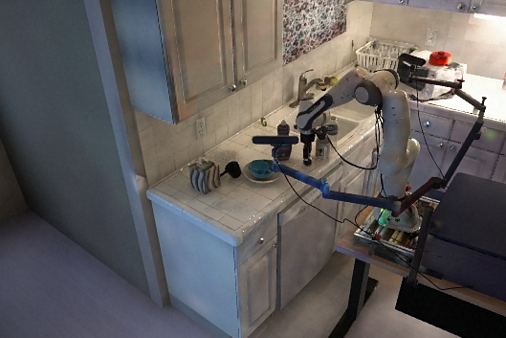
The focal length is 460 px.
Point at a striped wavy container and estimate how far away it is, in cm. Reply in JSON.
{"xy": [199, 177], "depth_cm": 236.1}
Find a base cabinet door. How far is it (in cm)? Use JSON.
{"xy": [253, 313], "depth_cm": 256.4}
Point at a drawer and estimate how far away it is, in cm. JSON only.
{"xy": [258, 236], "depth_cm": 227.6}
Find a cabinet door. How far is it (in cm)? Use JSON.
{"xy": [201, 30], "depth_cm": 189.9}
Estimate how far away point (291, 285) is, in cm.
277.8
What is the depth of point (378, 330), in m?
2.74
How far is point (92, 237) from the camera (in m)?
3.28
